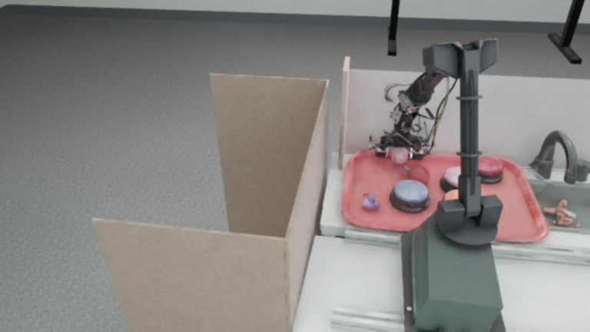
Estimate the camera's range to the orange tiger plush toy at <563, 214>. No need to be exact. Reply in plain English.
=> Its depth is about 103 centimetres.
Give the depth of the red plush vegetable at <420, 170> relative to the camera. No need to be exact. Reply in plain English.
=> It's roughly 104 centimetres from the lens.
How far into the scene is the blue button at <416, 194>, counting from the camera? No need to be exact. Reply in plain English.
=> 98 centimetres, roughly.
Not the pixel distance, the real one: how far is the blue button at <416, 194> from the orange tiger plush toy at <563, 214>? No need to be exact. Reply in plain English.
=> Roughly 35 centimetres.
From where this photo was taken, how far away is the surface at <278, 158>? No need to be exact. Reply in plain English.
=> Depth: 125 centimetres.
Does the camera see the surface at <250, 191> from a shorter distance than the surface at <273, 240>? Answer yes or no.
=> No
